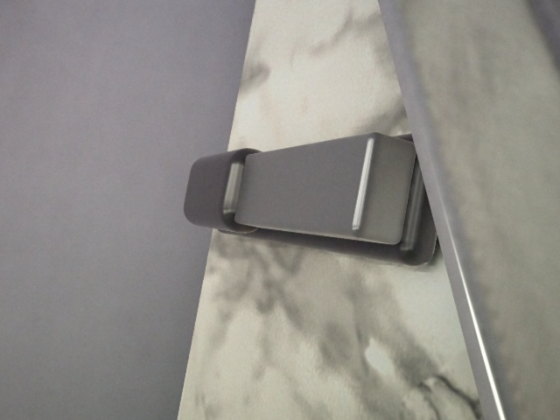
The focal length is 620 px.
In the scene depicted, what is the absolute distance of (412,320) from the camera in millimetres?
147

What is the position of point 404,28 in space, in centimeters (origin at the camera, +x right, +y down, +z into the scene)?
(2.3, -3.3, 11.3)

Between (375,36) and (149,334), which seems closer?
(375,36)

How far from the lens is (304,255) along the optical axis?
205mm

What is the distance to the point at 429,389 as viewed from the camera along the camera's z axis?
0.14 meters

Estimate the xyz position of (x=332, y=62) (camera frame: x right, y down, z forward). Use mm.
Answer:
(18, -51, 214)

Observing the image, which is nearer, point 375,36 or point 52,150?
point 375,36

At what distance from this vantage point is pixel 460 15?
0.393ft

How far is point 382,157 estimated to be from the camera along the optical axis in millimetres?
137

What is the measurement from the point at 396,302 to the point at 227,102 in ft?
0.76

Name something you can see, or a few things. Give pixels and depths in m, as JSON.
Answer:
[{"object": "stapler", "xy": [372, 196], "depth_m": 0.137}]

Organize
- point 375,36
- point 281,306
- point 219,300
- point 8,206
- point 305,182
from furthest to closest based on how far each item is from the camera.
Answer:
point 8,206 → point 219,300 → point 281,306 → point 375,36 → point 305,182

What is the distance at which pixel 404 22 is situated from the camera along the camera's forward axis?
0.11 meters

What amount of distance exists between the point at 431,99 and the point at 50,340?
28.3cm

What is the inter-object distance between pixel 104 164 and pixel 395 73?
0.677 feet

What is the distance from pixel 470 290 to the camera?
8.4 cm

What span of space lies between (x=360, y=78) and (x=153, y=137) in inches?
7.10

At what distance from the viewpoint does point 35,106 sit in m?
0.32
